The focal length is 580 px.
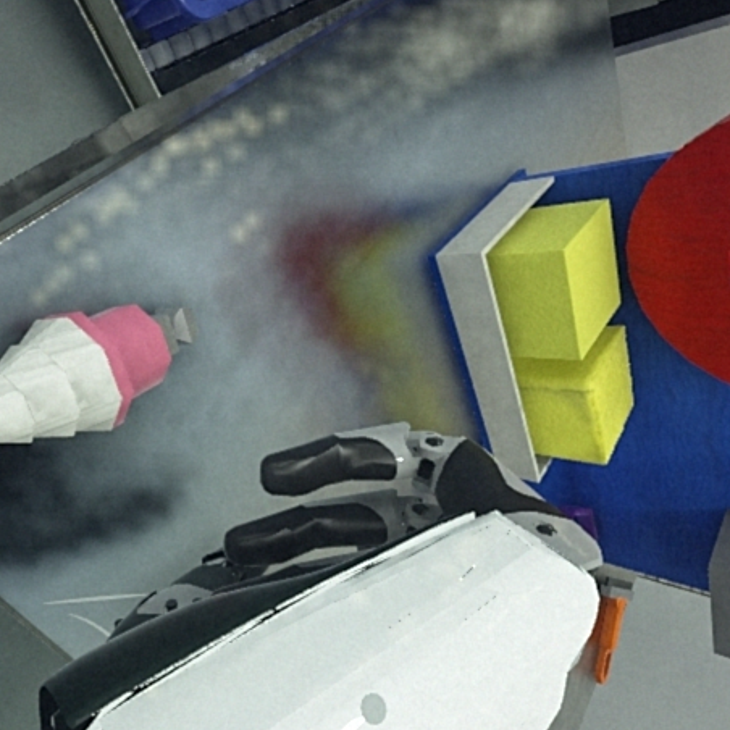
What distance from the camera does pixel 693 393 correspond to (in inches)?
14.45

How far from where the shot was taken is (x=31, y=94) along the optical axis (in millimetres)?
822

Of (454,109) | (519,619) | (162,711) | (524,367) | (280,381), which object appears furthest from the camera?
(524,367)

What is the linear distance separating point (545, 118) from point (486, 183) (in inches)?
3.41

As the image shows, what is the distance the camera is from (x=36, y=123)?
828mm

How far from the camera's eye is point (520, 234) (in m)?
0.305

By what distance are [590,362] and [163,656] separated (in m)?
0.300

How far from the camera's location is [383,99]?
26.9 centimetres

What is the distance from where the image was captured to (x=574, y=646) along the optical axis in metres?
0.092

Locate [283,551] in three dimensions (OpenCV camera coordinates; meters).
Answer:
(-0.019, 0.042, 0.126)

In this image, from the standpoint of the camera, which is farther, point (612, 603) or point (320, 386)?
point (612, 603)

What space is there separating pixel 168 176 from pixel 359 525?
12.8 centimetres

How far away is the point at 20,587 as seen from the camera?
0.156 meters

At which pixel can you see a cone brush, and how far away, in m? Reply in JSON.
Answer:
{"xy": [91, 354], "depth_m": 0.138}

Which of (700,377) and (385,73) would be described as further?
(700,377)

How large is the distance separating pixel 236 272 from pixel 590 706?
1035 millimetres

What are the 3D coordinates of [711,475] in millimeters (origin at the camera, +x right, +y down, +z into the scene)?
(219, 73, 394)

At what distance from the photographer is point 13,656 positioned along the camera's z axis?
83.1cm
